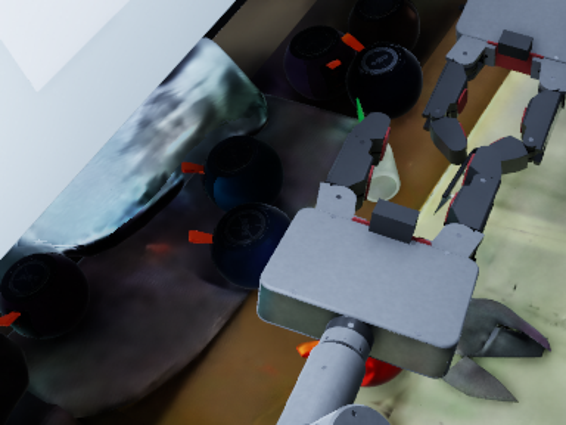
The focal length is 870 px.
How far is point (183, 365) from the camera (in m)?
1.26
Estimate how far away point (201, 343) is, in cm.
127.7
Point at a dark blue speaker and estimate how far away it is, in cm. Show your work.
Location: (226, 174)
Edges: (206, 195), (278, 155)
Apparent span = √((278 - 206)² + (195 - 155)²) = 82 px
Real span ≈ 13.1 cm
Distance = focal length · real span / apparent span = 870 · 13.1 / 82 = 139.0 cm
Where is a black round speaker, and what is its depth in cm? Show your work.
Location: (386, 68)
Edges: (346, 72), (422, 85)
Apparent span = √((422 - 346)² + (85 - 72)²) = 77 px
Real span ≈ 13.1 cm
Distance = focal length · real span / apparent span = 870 · 13.1 / 77 = 148.0 cm
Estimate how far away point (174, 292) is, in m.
1.36
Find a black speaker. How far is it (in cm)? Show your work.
Location: (58, 289)
Edges: (44, 252), (44, 337)
Apparent span = 337 - 252 = 85 px
Real span ≈ 12.8 cm
Distance = focal length · real span / apparent span = 870 · 12.8 / 85 = 131.0 cm
